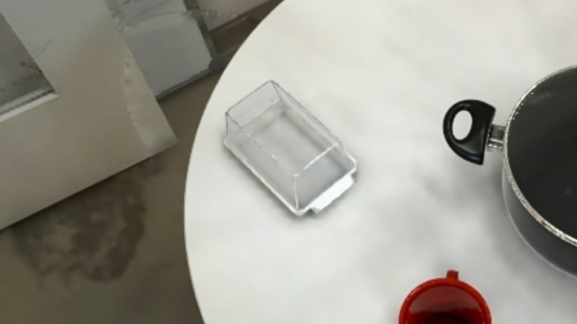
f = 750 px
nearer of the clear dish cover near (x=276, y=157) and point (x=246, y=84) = The clear dish cover near (x=276, y=157)
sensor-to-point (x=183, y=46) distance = 1.93 m
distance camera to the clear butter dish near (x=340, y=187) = 0.90 m
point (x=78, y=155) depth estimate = 1.80 m
